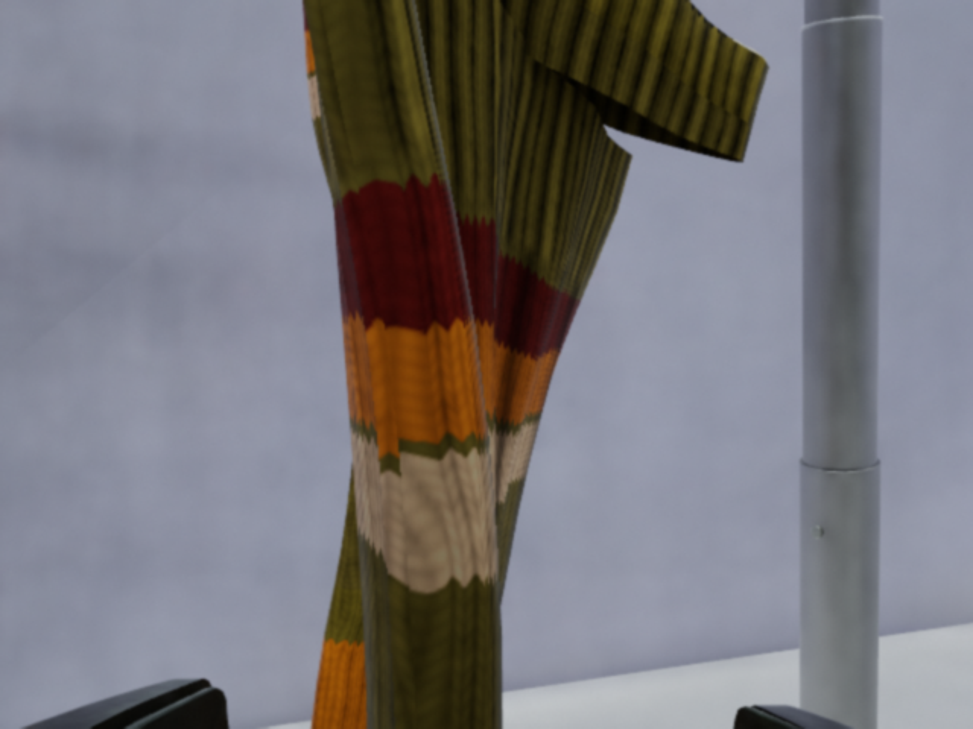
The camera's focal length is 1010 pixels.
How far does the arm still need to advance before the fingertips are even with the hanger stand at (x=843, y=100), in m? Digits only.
0.218
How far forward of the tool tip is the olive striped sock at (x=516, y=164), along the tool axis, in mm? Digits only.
22
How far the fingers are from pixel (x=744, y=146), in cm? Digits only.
5.8
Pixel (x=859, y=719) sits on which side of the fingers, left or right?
right
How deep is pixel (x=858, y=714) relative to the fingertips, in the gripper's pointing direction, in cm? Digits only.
14.5
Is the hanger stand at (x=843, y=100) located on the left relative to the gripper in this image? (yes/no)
no
